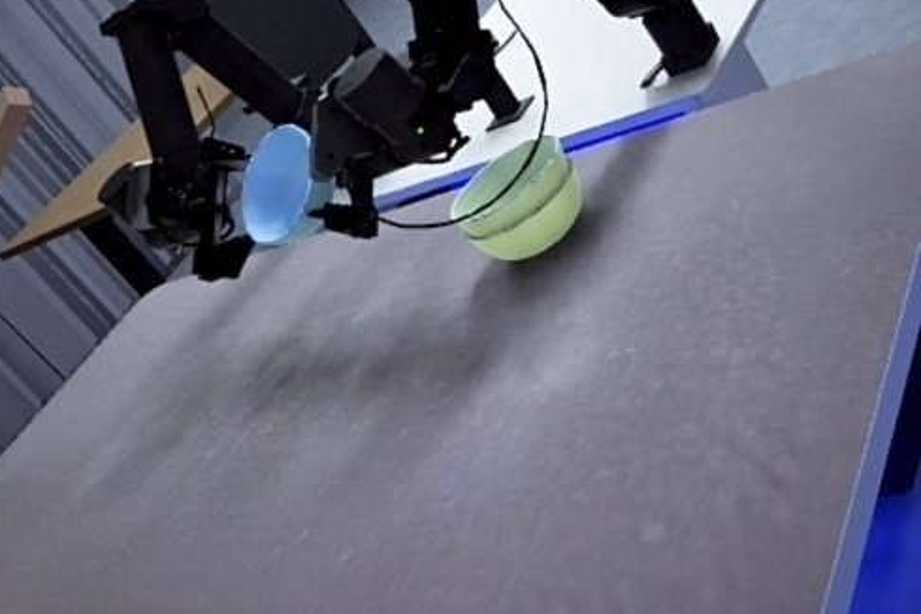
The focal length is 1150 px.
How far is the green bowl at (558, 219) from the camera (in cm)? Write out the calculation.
Actual span ≈ 11.6 cm
Opposite edges: (485, 252), (579, 185)
Span in the image = √((579 − 485)² + (252 − 185)²) = 115 px
Distance = focal length × actual span ÷ span in the image = 1150 × 11.6 ÷ 115 = 116.0 cm
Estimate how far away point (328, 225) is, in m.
1.139
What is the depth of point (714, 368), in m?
0.855
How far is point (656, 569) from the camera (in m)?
0.729
